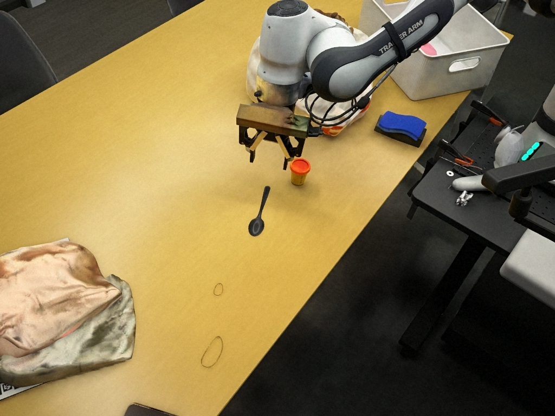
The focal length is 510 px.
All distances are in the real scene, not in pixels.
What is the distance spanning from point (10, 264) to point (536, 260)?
1.094 meters

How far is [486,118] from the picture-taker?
1.510m

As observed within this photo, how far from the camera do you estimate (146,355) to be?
94.1 centimetres

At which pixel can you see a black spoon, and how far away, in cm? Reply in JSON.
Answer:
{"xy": [255, 227], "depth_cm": 114.0}

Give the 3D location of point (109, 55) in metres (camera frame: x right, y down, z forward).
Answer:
(-0.495, -0.448, 1.509)

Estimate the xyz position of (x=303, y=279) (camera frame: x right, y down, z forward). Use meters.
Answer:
(0.054, 0.149, 1.074)

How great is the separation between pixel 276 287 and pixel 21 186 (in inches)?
24.71

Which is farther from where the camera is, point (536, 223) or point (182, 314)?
point (182, 314)

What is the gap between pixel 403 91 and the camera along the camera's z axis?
1.514 m

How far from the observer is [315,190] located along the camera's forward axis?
1.236m

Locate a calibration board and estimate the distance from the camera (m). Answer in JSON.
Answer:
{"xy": [7, 393], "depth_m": 0.872}

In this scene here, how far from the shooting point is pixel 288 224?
1.163 metres

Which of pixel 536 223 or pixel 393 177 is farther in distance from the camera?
pixel 393 177

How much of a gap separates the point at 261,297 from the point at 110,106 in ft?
2.277

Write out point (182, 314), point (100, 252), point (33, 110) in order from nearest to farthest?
point (182, 314) → point (100, 252) → point (33, 110)

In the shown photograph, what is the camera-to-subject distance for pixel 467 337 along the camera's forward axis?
1642 mm

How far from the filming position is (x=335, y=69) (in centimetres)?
84.3

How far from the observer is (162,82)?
1450 millimetres

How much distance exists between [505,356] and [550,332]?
19.9cm
